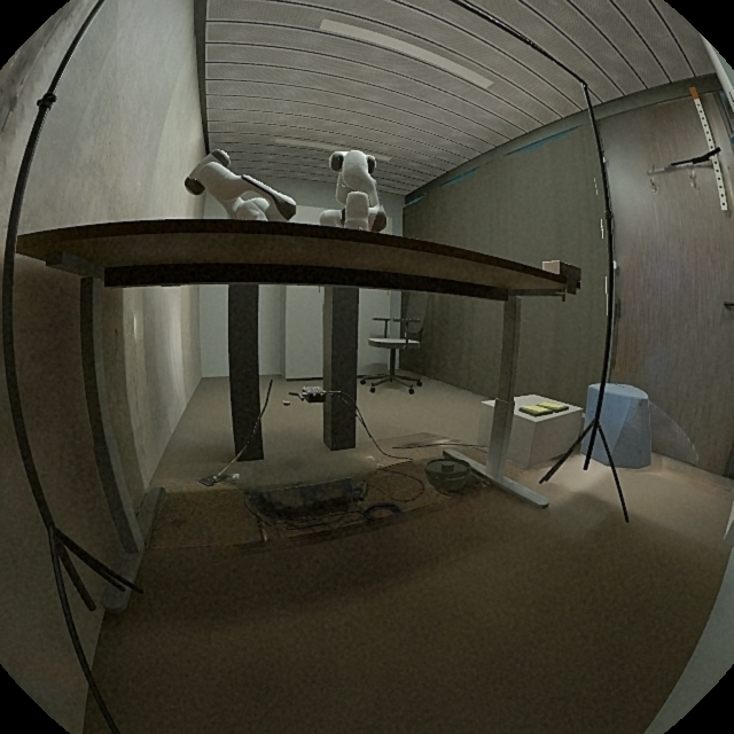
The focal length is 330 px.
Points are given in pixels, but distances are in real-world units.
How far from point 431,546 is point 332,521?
14.24 inches

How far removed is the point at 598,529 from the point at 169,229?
150.5cm

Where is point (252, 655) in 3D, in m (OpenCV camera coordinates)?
(-0.251, 0.635, 0.485)

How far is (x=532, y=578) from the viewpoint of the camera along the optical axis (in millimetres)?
724

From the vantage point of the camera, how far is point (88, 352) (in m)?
0.594

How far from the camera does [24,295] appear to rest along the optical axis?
371 millimetres

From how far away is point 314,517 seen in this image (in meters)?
1.068

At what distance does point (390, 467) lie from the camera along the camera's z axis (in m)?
1.517

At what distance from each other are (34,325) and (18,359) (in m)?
0.095

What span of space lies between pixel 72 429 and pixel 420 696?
3.265 ft

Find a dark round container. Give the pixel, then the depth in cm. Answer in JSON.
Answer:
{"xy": [460, 469], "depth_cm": 136.9}

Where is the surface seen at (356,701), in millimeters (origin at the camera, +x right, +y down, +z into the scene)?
(-21, 655, 396)

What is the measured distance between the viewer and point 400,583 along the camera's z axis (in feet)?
2.507

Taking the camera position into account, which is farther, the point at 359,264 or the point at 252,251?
the point at 359,264

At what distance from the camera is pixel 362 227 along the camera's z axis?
1.085 m

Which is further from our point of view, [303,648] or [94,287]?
[94,287]

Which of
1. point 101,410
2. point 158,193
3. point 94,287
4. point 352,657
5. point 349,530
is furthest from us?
point 158,193

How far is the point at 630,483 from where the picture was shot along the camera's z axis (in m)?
1.160
